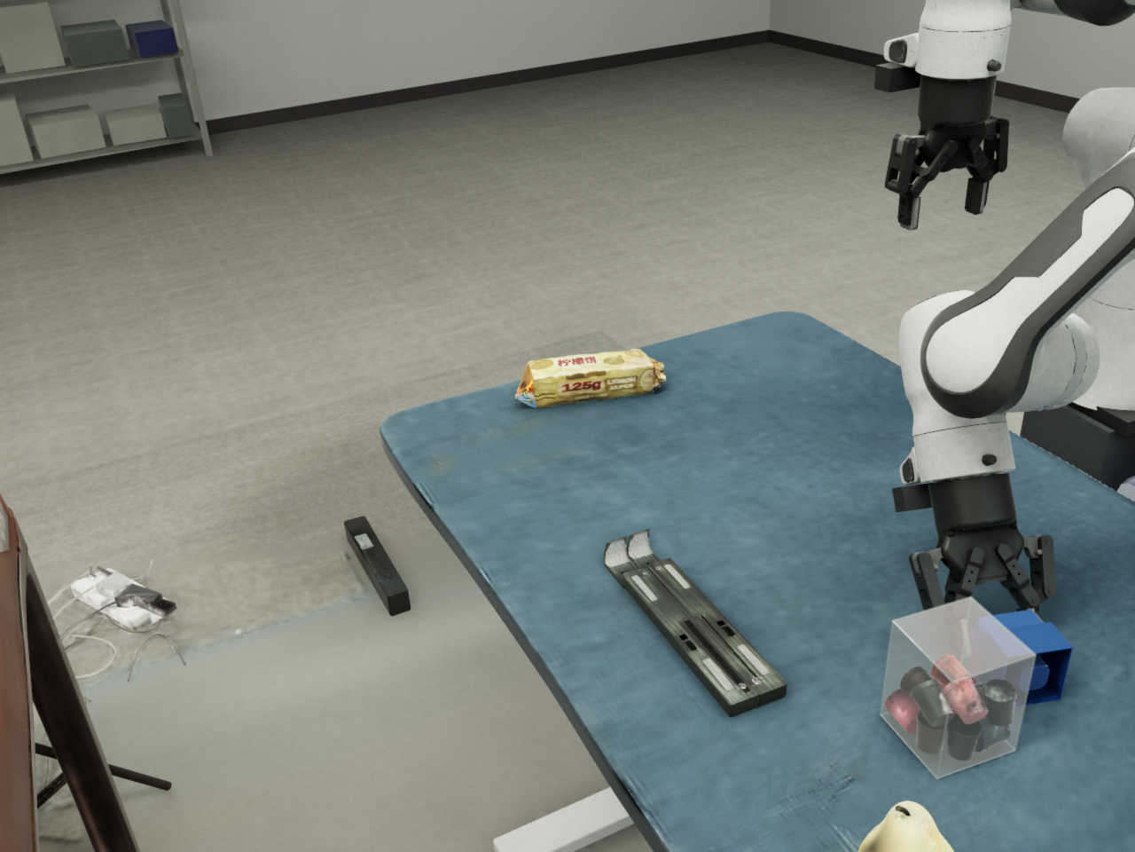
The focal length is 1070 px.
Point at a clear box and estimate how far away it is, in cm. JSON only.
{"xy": [931, 682], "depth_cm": 88.8}
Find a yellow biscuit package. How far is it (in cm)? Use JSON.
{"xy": [562, 376], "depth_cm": 149.4}
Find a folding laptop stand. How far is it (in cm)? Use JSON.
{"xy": [725, 658], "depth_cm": 103.1}
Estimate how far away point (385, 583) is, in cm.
234.1
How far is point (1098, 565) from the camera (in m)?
1.149
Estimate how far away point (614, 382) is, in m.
1.514
